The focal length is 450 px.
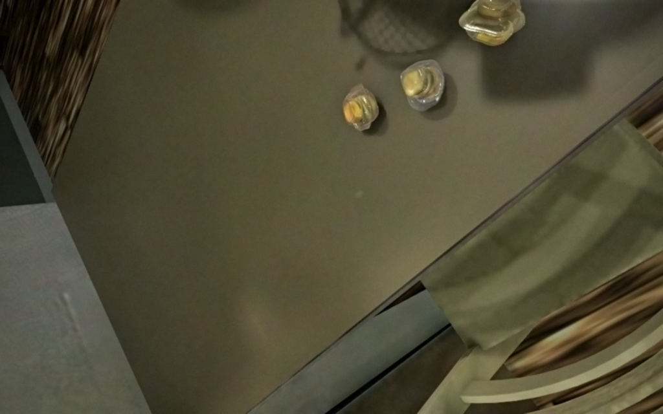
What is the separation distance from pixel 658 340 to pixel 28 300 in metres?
1.560

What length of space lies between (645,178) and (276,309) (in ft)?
1.640

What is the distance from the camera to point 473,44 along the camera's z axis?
1.315 feet

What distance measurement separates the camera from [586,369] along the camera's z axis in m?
0.544

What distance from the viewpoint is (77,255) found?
1562 millimetres

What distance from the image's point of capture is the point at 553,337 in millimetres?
1257

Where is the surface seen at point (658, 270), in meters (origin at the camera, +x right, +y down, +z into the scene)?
(0.786, 0.152, 1.091)

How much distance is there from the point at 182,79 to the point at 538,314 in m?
0.629

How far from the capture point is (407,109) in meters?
0.448

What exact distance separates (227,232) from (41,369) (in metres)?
1.028

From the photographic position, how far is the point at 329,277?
533 millimetres

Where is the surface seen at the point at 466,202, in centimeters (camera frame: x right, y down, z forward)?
(12.5, -0.4, 42.1)

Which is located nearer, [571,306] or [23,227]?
[571,306]

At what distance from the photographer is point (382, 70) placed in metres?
0.460

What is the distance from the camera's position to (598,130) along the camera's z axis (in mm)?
350

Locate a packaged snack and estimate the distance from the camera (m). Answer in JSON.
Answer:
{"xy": [423, 83], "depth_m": 0.395}

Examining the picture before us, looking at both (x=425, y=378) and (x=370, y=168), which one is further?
(x=425, y=378)

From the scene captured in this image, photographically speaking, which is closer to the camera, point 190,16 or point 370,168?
point 370,168
